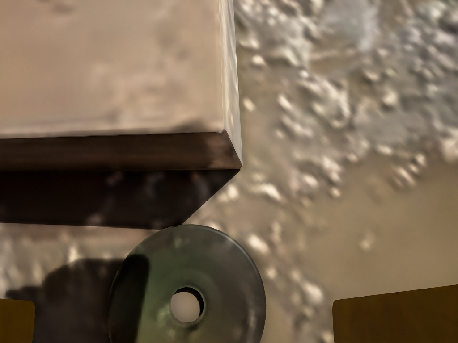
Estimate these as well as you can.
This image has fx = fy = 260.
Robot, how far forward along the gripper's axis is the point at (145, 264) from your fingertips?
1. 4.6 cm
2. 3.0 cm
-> 1
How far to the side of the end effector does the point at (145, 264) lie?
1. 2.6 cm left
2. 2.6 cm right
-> 1
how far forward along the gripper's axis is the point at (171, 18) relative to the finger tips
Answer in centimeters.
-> 0.7 cm
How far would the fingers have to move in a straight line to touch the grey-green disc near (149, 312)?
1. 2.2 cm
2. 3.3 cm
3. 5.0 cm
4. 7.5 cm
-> 3
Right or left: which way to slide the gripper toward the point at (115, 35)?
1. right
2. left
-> 2
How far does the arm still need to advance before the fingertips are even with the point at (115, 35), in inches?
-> 0.3 in
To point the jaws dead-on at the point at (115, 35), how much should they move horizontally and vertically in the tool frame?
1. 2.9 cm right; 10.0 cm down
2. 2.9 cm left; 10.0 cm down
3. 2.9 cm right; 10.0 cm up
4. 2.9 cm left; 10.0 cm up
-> 4
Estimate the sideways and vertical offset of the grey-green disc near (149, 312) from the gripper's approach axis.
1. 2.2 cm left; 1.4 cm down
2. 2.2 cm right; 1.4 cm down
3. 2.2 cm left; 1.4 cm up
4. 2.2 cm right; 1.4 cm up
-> 1
